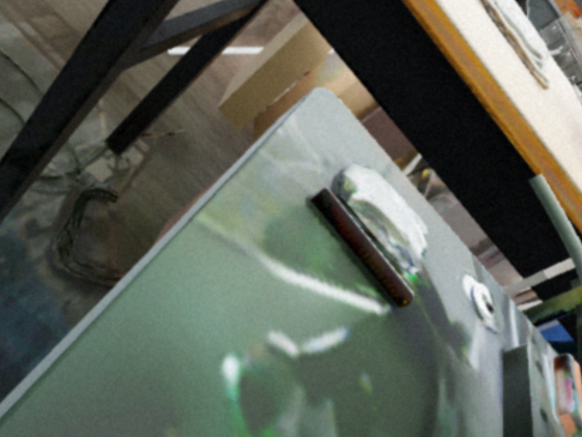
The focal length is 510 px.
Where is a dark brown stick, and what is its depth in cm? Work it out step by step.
Position in the image: (322, 196)
Edges: (317, 192), (408, 304)
Size in the image = √((408 − 317)² + (304 − 192)²) = 144 px
True size ≈ 5.3 cm
Distance = focal length × true size / size in the image = 510 × 5.3 / 144 = 18.8 cm
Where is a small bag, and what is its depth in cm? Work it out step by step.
Position in the image: (368, 206)
Edges: (339, 175), (424, 259)
Size in the image = √((424 − 339)² + (259 − 175)²) = 120 px
True size ≈ 4.8 cm
Distance = focal length × true size / size in the image = 510 × 4.8 / 120 = 20.4 cm
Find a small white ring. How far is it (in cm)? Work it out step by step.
Position in the image: (491, 322)
Edges: (475, 283), (499, 332)
Size in the image = √((499 − 475)² + (332 − 283)²) = 55 px
True size ≈ 2.5 cm
Distance = focal length × true size / size in the image = 510 × 2.5 / 55 = 23.2 cm
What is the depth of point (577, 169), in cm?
42.1
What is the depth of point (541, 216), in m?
0.46
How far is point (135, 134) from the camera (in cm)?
114.0
